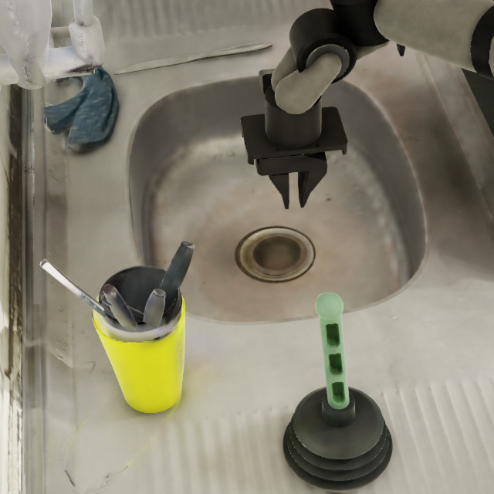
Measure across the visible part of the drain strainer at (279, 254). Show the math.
Real span ~ 6.9 cm
Edge pixels: (247, 254), (307, 254)
Apparent span = 307 - 247 = 60 px
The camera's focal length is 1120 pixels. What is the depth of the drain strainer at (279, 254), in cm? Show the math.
Depth = focal length * real span / apparent span = 1120 * 6.9 / 60 = 128.8 cm
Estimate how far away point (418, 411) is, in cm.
99.5
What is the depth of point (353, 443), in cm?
92.2
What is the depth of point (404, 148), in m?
1.253
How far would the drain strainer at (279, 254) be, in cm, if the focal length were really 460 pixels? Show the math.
Depth = focal length * real span / apparent span = 460 * 6.9 / 60 = 52.9 cm
